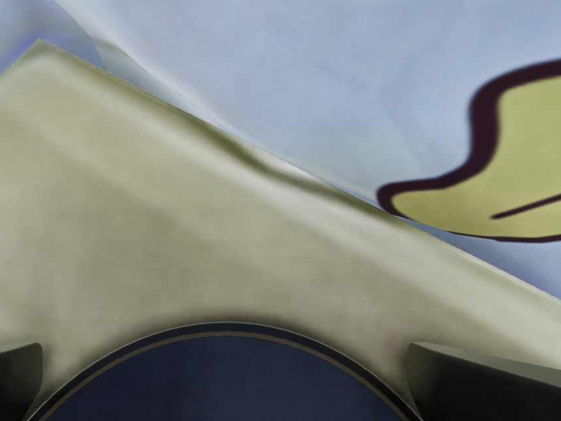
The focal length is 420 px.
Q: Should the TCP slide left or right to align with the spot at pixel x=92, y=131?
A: Left.
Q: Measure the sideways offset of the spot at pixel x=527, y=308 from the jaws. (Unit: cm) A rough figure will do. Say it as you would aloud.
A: Right eight centimetres.
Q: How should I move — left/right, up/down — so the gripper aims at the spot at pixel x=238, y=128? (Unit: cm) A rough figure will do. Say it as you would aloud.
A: Right zero centimetres; up six centimetres.
